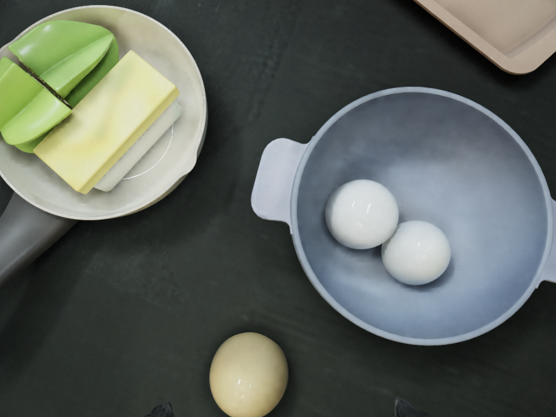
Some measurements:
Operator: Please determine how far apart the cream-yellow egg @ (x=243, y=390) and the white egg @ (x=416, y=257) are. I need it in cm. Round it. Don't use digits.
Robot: eleven centimetres
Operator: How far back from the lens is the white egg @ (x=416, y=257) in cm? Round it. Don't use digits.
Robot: nineteen centimetres
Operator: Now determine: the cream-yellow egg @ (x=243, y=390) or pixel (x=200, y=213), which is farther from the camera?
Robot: pixel (x=200, y=213)
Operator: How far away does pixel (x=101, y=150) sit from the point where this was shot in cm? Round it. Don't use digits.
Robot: twenty centimetres
